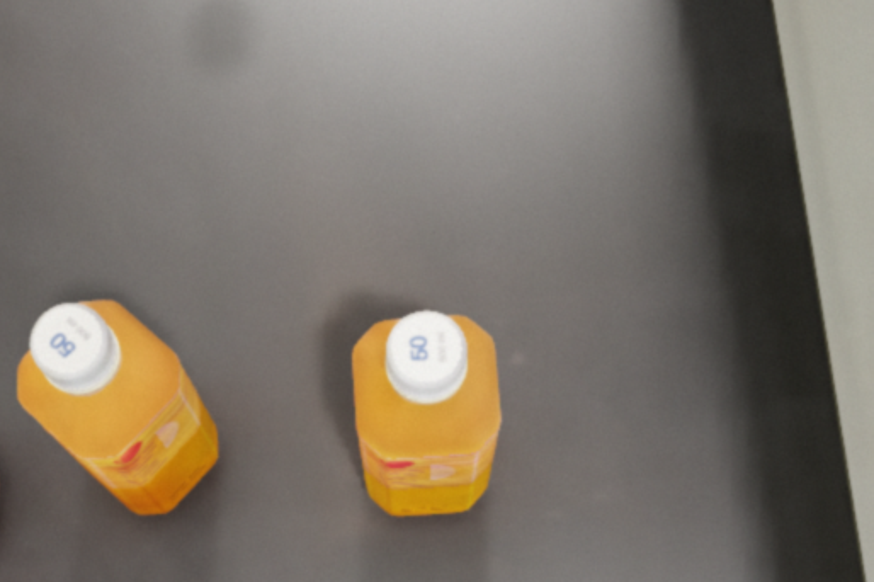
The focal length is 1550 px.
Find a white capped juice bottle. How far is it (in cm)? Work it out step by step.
Position in the image: (148, 404)
Edges: (73, 457), (176, 354)
Size in pixels = sqrt((176 - 73)^2 + (457 - 354)^2) = 146 px
Real size: about 6.3 cm
Depth = focal length * real size / size in pixels = 1550 * 6.3 / 146 = 66.9 cm
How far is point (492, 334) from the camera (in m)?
0.828
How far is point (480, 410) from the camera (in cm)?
64.6
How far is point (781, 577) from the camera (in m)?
0.788
